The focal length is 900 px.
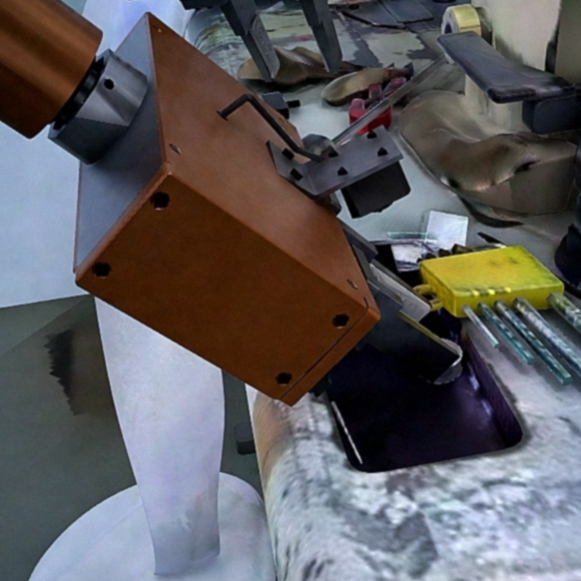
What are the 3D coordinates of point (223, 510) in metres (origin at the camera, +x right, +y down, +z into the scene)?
(-0.089, 0.290, 1.188)

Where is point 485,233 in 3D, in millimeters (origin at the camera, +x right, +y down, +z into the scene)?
(101, -30, 463)

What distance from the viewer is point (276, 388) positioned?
28.4cm

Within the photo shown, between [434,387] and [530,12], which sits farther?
[530,12]

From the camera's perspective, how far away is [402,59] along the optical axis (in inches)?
27.06

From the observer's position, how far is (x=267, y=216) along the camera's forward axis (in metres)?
0.270

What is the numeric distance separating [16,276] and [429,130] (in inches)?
58.19

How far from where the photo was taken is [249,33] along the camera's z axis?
21.00 inches

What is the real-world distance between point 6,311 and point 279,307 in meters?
1.737

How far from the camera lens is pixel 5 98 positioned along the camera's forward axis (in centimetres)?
27.9

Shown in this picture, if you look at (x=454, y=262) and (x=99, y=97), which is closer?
(x=99, y=97)

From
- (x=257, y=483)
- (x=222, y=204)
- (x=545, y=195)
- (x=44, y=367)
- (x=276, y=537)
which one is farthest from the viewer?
(x=44, y=367)

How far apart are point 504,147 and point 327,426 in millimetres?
196

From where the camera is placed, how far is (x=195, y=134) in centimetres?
28.1

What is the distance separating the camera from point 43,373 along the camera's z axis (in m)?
1.710

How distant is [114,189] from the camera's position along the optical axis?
268 mm

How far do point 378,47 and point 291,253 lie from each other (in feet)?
1.625
